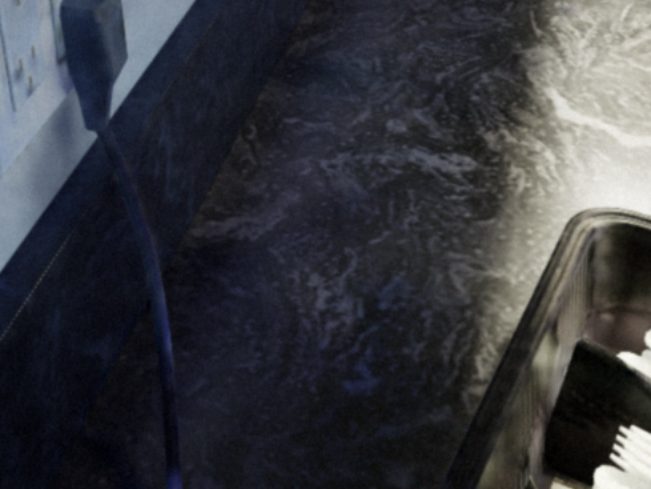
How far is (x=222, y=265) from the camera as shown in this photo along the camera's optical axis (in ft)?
1.968

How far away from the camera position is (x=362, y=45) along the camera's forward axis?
0.807 meters

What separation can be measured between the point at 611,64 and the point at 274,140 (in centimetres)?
27.1

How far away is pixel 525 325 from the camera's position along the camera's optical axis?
461 mm

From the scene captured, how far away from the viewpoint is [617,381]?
0.457 m

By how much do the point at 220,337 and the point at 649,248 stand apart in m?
0.220

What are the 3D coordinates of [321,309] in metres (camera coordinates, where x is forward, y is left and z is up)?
(0.576, 0.003, -0.036)

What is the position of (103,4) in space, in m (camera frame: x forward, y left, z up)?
(0.417, 0.092, 0.099)

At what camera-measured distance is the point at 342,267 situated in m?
0.605

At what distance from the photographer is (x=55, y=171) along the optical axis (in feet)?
1.509

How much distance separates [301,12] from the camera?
83.9 cm

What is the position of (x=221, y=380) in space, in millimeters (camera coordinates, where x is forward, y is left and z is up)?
(531, 54, -70)

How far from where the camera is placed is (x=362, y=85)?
761 mm

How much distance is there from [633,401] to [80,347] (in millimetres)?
247

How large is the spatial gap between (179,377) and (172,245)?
0.319 feet

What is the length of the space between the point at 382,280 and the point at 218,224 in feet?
0.352

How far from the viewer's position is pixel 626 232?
523 mm

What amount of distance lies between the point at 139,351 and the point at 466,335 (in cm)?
17.6
